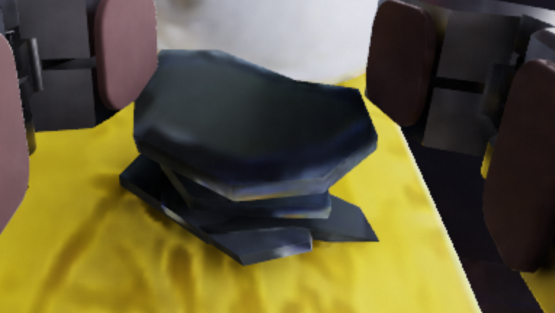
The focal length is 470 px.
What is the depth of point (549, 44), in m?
0.071
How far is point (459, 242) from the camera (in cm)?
103.8
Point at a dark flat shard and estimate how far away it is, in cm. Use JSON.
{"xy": [224, 144], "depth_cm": 12.6}
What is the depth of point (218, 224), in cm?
13.7
